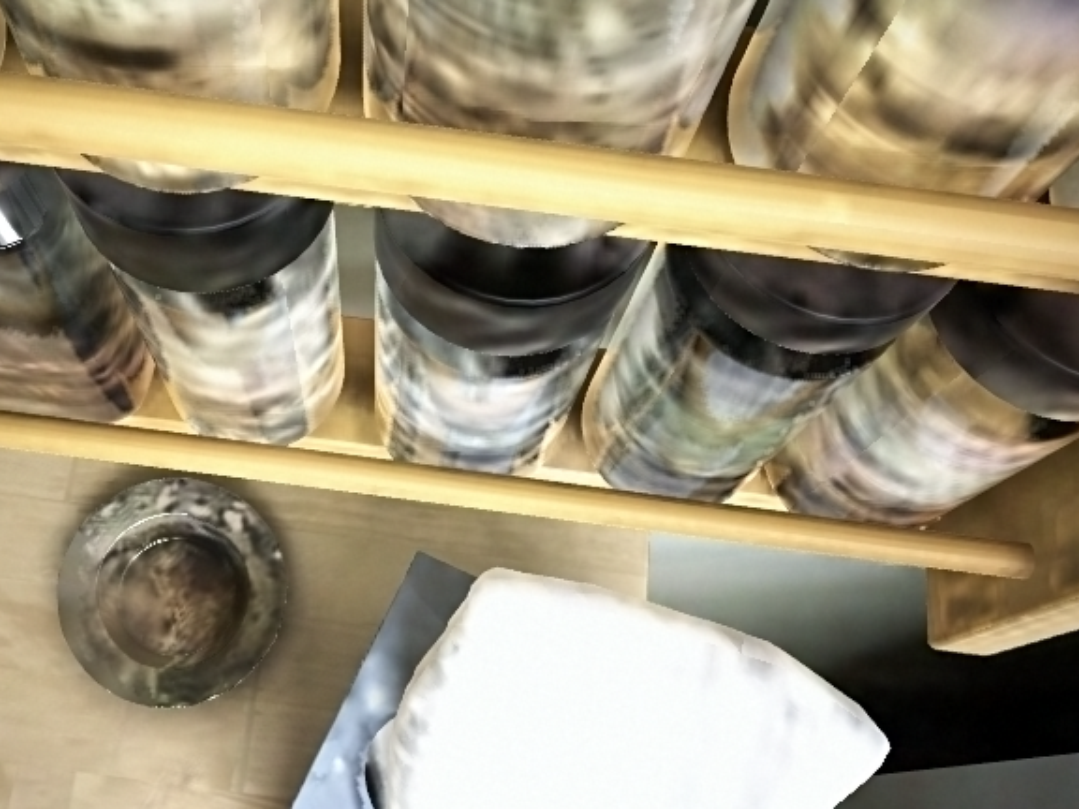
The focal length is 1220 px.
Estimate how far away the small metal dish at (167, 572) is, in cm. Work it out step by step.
Physical size ≈ 8.8 cm
Edges: (172, 478), (172, 707)
Apparent size = 707 - 478 = 229 px
Depth = focal length * physical size / apparent size = 1220 * 8.8 / 229 = 46.9 cm
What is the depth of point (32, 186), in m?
0.204
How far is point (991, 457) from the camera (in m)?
0.224
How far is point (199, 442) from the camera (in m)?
0.248
